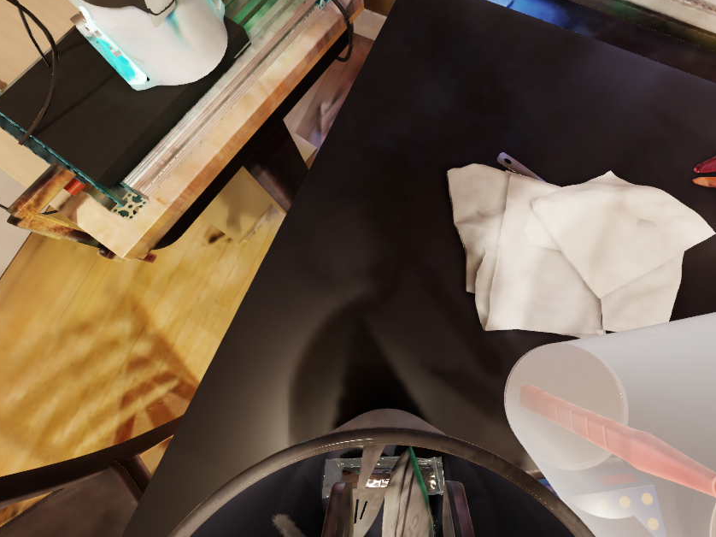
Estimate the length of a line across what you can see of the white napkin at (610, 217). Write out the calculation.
Actual span ≈ 15.8 cm
Edge pixels: (590, 179), (642, 275)
Apparent span = √((642 - 590)² + (275 - 179)²) = 109 px
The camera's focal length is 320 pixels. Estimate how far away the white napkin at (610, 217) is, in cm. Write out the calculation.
Distance = focal length · actual span / apparent span = 320 · 15.8 / 109 = 46.4 cm
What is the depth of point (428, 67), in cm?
52.9
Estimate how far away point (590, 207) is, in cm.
44.1
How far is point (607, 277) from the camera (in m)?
0.430
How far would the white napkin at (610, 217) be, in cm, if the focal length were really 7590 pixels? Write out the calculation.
Distance = focal length · actual span / apparent span = 7590 · 15.8 / 109 = 1100.2 cm
